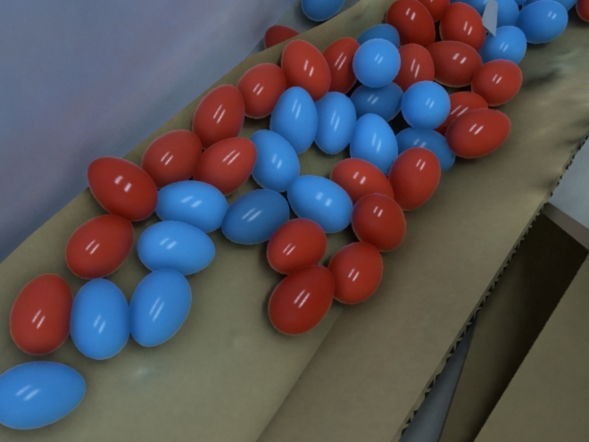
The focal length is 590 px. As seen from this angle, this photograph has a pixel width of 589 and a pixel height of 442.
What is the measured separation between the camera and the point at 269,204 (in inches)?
12.17

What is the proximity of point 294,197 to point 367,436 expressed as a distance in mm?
132

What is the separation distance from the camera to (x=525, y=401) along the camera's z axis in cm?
26.2

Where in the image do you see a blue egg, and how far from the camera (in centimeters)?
(174,241), 28.4 centimeters

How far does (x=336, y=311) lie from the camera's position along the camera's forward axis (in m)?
0.318

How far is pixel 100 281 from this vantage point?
0.273 meters

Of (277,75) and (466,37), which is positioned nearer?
(277,75)

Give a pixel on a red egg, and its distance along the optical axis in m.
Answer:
(367, 267), 0.303 m

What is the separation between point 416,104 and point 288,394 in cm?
18.0

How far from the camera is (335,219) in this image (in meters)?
0.321

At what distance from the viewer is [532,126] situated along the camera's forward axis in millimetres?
370

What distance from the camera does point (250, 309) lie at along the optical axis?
0.306m

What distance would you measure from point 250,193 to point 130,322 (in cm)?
9.3

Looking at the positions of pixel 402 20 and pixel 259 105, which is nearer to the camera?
pixel 259 105

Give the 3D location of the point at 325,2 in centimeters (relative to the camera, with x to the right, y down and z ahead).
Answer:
(2.1, -15.5, 41.9)

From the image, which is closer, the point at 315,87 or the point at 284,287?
the point at 284,287

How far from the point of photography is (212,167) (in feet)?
1.029

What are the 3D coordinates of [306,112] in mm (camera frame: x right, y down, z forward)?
(7, -63, 341)

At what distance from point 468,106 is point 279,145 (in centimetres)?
12.4
